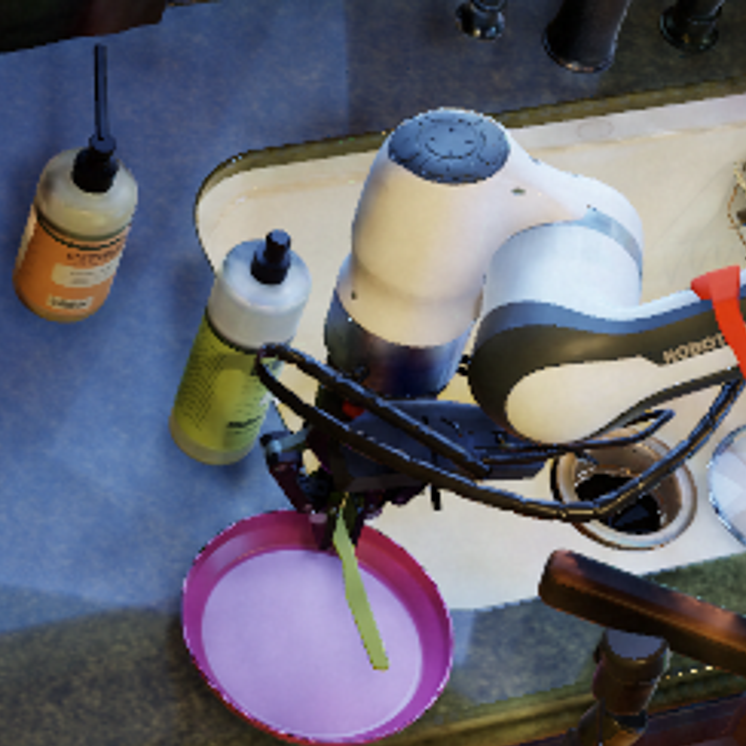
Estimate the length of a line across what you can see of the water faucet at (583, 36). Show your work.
True size ≈ 5.9 cm
Edges: (541, 36), (616, 36)
Size in pixels = 616 - 541 = 75 px
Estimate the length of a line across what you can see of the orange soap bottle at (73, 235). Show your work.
True size ≈ 6.6 cm
Edges: (27, 222), (122, 250)
Size in pixels = √((122 - 27)² + (250 - 222)²) = 99 px
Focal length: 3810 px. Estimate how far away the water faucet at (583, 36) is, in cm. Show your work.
Distance = focal length · true size / size in pixels = 3810 · 5.9 / 75 = 299.7 cm
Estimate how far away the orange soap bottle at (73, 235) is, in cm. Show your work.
Distance = focal length · true size / size in pixels = 3810 · 6.6 / 99 = 254.0 cm
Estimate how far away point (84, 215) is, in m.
2.528
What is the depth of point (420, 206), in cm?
224.5
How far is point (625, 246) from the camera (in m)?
2.290
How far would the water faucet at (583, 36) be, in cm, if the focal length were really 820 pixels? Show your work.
Distance = focal length · true size / size in pixels = 820 · 5.9 / 75 = 64.5 cm
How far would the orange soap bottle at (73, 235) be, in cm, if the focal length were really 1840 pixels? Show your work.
Distance = focal length · true size / size in pixels = 1840 · 6.6 / 99 = 122.7 cm
